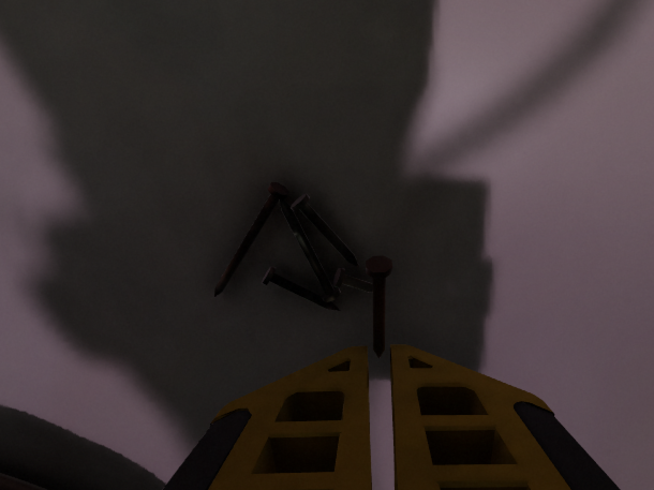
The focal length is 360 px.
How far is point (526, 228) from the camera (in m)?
0.10
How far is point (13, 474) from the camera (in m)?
0.15
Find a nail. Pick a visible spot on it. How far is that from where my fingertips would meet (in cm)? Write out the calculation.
Where the fingertips would meet: pixel (379, 357), depth: about 9.0 cm
Nail: pixel (335, 240), depth: about 10.3 cm
Ahead = object depth - fingertip depth = 10.3 - 9.0 = 1.3 cm
Right of the fingertips: about -1.2 cm
Down from the fingertips: about -2.8 cm
Straight-line distance = sqrt(ahead^2 + right^2 + down^2) = sqrt(1.3^2 + (-1.2)^2 + (-2.8)^2) = 3.3 cm
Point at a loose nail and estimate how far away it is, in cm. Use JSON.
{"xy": [374, 264], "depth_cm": 7.5}
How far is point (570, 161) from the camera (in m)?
0.10
